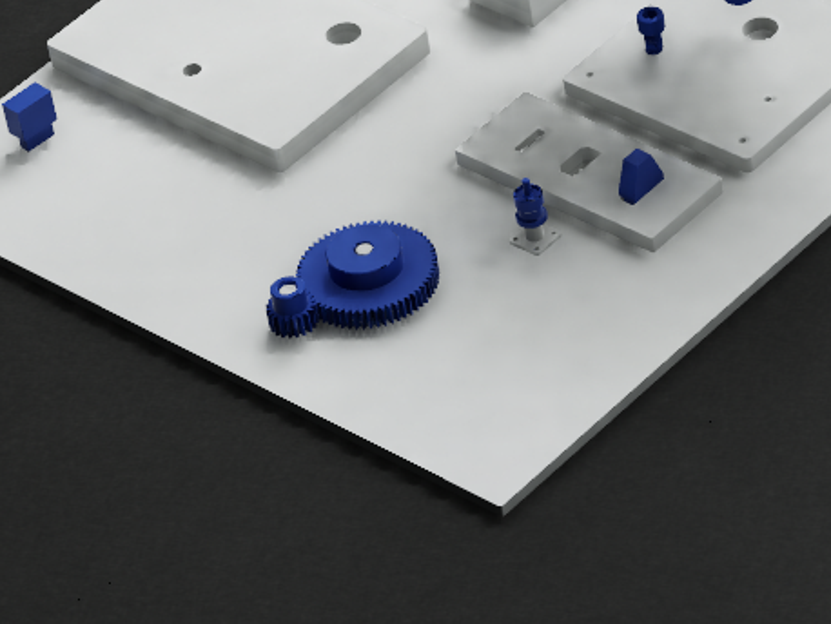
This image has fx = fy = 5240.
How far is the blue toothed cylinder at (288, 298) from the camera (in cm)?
231.9
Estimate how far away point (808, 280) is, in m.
2.292
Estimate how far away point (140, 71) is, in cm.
244.0
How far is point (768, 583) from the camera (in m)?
2.149
